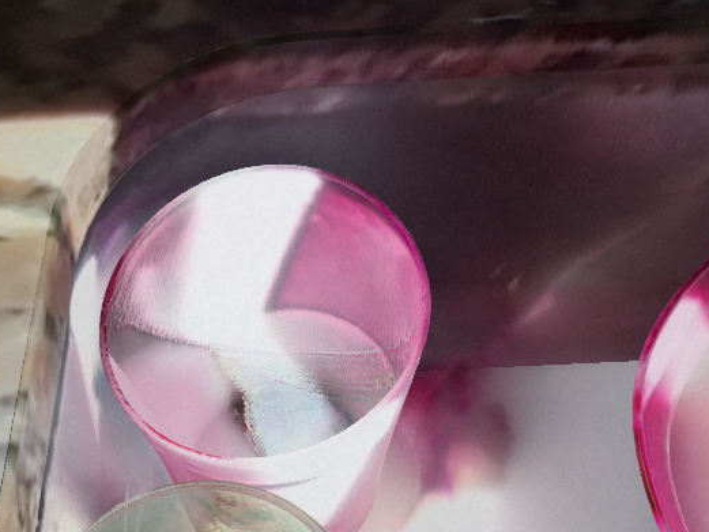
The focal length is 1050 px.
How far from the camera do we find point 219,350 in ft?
1.09

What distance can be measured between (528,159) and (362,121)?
0.174ft

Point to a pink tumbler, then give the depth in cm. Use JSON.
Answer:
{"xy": [304, 272], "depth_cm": 31.2}

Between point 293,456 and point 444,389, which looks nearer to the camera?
point 293,456

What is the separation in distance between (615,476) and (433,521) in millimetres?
60

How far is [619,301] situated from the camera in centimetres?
36.9

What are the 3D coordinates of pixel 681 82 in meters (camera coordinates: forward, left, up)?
(0.299, -0.091, 0.051)

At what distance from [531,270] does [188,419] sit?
0.12 metres

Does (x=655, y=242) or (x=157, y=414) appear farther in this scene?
(x=655, y=242)

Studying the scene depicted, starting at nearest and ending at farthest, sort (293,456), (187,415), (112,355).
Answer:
(293,456) < (112,355) < (187,415)

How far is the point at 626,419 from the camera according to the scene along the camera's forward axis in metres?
0.35

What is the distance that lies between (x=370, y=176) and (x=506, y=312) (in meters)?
0.08

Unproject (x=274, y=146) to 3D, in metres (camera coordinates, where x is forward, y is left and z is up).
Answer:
(0.310, 0.024, 0.035)

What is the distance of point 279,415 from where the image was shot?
353 millimetres

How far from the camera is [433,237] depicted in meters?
0.34

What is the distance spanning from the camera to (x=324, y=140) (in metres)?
0.31

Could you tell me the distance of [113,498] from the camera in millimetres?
285

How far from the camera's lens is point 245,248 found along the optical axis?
0.999 ft
